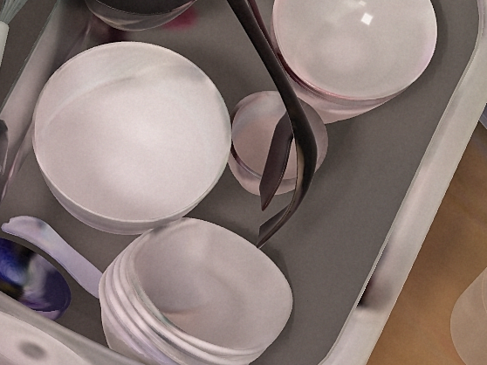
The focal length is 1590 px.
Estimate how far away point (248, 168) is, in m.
0.858
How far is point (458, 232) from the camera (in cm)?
92.4
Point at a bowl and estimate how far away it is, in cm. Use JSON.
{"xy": [386, 40], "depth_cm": 89.2}
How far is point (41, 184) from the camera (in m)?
0.890
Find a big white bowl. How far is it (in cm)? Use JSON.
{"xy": [125, 117], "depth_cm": 89.8}
